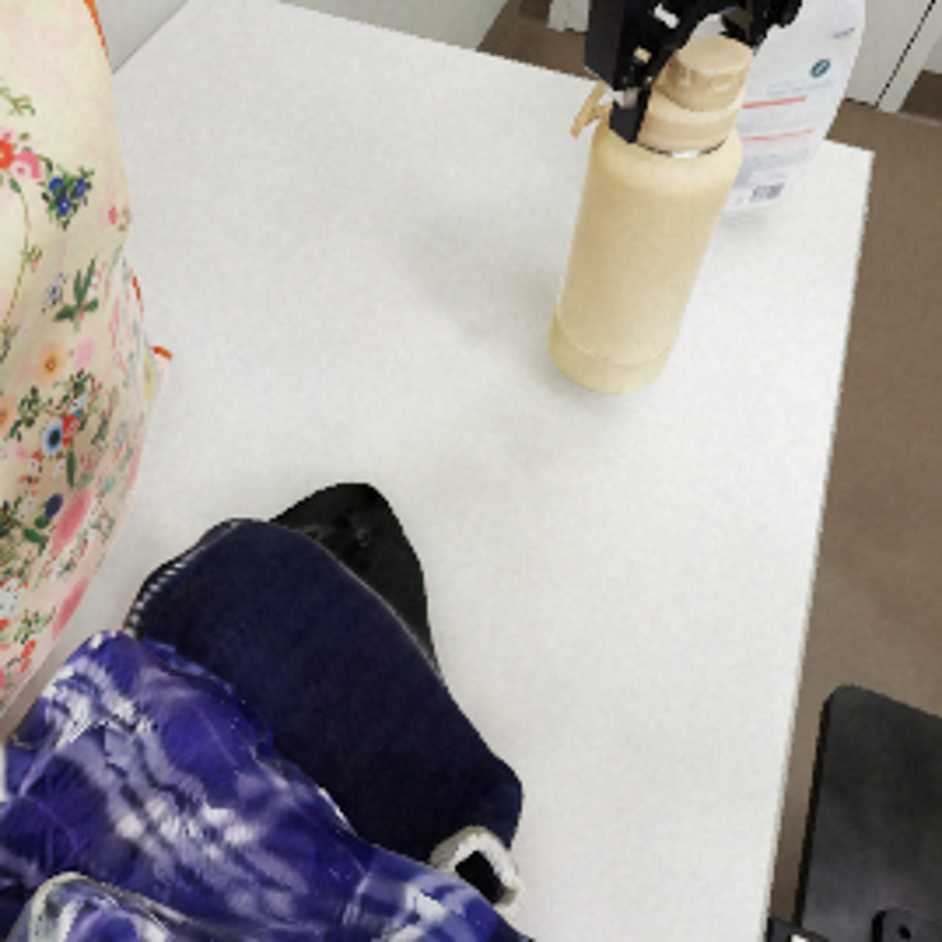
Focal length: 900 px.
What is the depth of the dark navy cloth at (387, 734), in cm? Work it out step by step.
Real span ≈ 24.5 cm
Edge pixels: (185, 553), (511, 845)
Apparent span = √((511 − 185)² + (845 − 553)²) = 438 px
Depth = focal length × real span ÷ apparent span = 900 × 24.5 ÷ 438 = 50.3 cm
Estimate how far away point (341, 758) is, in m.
0.446
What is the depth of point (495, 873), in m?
0.479
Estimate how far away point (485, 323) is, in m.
0.753
